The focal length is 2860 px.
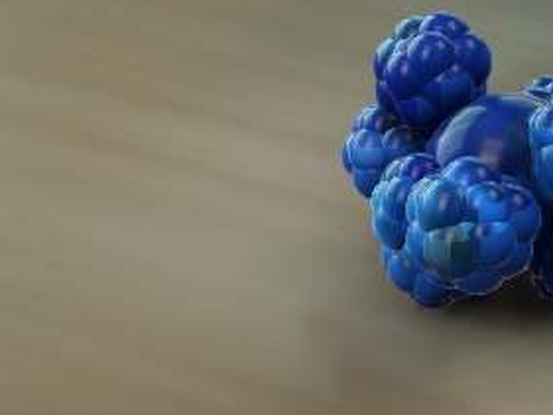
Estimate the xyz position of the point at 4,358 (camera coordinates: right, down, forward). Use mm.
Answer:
(-39, 22, 416)

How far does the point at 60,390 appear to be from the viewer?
408 mm

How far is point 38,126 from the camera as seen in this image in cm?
47.2

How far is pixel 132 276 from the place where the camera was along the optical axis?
0.432m

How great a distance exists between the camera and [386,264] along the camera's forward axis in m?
0.416

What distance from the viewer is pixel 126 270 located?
17.05 inches

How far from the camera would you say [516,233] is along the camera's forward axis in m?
0.396

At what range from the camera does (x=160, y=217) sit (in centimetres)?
44.5

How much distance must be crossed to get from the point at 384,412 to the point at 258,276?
40 millimetres

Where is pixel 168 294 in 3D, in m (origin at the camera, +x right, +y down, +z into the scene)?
(-0.016, 0.013, 0.427)

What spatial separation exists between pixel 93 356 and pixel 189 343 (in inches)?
0.55

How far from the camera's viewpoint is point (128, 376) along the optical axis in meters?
0.410

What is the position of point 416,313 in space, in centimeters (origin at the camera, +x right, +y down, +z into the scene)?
(2.0, 1.5, 41.7)

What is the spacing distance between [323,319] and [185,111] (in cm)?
6.7

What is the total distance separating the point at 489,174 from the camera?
1.302 feet
